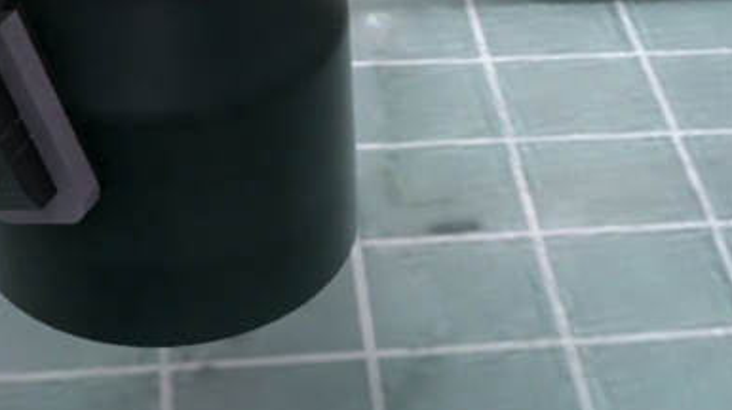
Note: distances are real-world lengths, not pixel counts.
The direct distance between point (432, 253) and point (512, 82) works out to 78 mm.
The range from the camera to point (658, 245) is 390 mm.
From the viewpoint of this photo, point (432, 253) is 385 mm away.
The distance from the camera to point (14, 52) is 237 mm.
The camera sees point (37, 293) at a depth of 280 mm.
